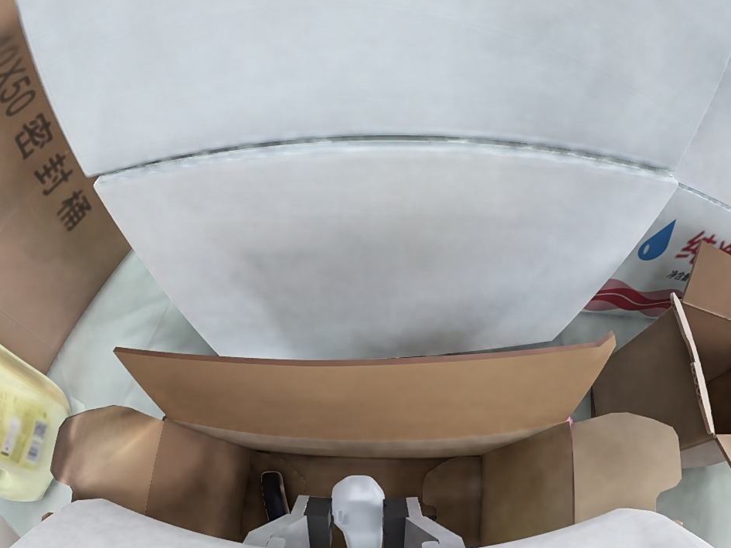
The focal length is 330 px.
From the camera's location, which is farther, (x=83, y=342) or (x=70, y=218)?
(x=83, y=342)

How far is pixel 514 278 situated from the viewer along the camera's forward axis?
20.5 centimetres

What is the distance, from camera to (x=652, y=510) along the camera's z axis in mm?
69

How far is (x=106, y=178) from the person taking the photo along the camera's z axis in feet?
0.412

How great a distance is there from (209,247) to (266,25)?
12.0 cm

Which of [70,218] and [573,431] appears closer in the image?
[573,431]

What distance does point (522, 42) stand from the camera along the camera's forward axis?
91 mm

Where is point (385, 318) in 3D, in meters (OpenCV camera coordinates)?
(0.014, 0.033, 0.237)

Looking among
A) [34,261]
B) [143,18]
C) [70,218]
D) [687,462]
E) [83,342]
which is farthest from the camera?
[83,342]

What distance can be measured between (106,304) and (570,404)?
48.5cm

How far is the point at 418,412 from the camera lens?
4.47 inches

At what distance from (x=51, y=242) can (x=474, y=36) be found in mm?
443

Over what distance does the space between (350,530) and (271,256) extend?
147mm

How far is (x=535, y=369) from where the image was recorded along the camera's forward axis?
102 mm

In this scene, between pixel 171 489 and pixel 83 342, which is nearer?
pixel 171 489

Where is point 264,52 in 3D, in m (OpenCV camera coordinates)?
(-0.037, -0.080, 0.095)

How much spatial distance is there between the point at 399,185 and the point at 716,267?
0.261 metres

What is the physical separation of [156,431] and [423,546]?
0.127 meters

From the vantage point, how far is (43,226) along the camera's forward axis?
23.9 cm

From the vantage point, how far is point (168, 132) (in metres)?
0.115

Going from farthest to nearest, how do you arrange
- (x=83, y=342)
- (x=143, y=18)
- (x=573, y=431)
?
(x=83, y=342), (x=573, y=431), (x=143, y=18)

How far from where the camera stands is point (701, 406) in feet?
0.323

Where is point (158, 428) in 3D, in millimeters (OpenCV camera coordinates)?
(-100, 74, 122)
